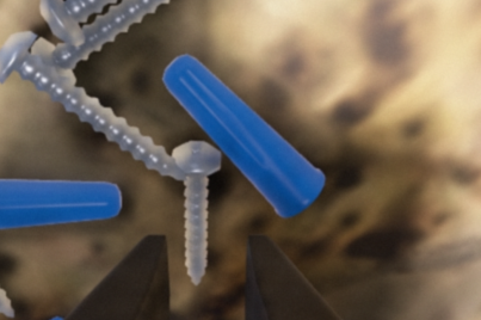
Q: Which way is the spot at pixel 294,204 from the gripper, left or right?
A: Right, no doubt.
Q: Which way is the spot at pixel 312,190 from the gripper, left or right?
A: Right, no doubt.
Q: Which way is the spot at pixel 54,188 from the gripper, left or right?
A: Left, no doubt.
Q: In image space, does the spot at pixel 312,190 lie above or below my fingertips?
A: The spot at pixel 312,190 appears above the fingertips in the picture.
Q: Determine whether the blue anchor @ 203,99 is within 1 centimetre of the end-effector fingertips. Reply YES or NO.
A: NO
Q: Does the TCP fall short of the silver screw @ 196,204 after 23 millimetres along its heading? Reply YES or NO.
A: NO
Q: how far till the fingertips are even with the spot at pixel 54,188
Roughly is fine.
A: Looks like 1 centimetre.
